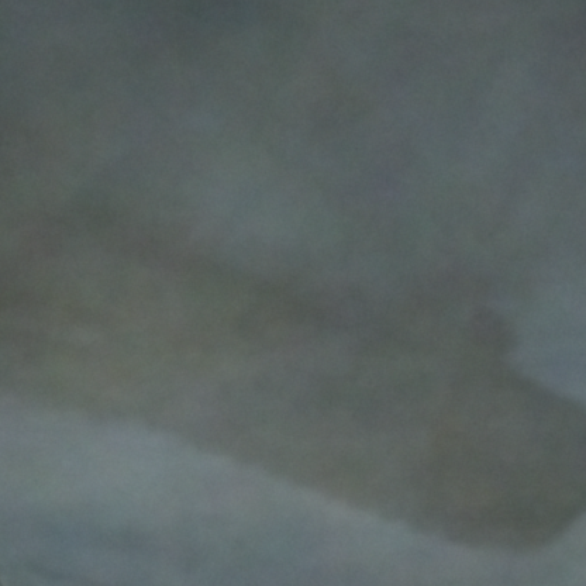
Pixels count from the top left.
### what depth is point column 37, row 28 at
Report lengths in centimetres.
4.2cm

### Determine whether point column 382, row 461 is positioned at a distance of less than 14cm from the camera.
yes

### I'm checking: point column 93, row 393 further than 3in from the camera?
no

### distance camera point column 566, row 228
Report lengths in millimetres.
51mm

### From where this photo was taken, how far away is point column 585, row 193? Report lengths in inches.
1.9in

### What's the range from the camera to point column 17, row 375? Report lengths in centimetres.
6.0cm

